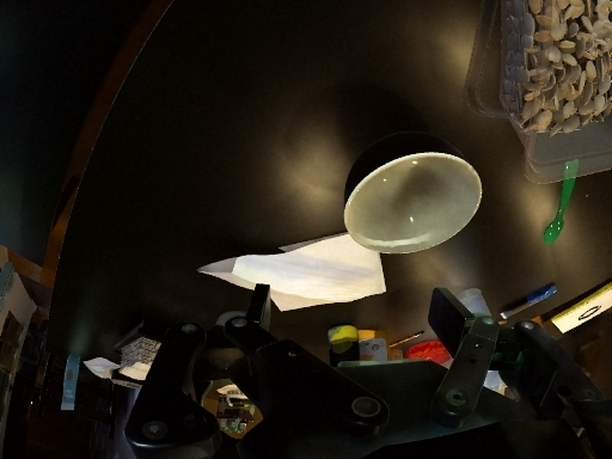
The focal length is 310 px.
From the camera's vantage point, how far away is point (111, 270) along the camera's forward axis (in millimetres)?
404

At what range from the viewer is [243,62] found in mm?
197

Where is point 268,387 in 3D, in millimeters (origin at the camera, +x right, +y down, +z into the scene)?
(-12, 49, 89)

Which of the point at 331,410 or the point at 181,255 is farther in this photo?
the point at 181,255

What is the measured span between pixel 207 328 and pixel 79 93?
1.741 feet

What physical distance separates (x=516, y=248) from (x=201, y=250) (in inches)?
17.31

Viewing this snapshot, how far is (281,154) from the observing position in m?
0.26

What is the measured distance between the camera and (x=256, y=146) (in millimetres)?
255

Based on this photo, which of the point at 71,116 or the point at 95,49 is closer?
the point at 95,49

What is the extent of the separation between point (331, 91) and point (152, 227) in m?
0.25

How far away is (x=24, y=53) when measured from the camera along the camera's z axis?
0.36 m

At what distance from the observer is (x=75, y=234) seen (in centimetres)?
33.6

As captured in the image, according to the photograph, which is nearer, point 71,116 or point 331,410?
point 331,410

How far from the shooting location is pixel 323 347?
2.197ft

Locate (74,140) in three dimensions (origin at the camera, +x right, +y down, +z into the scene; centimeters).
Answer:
(-50.9, -19.6, 54.4)

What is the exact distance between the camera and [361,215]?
268 millimetres

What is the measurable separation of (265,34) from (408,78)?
4.25 inches

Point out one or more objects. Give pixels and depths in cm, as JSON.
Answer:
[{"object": "bowl", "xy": [399, 201], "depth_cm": 28.5}, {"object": "clear lid", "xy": [487, 87], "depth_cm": 20.3}, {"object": "white napkin", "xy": [300, 273], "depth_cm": 38.6}]
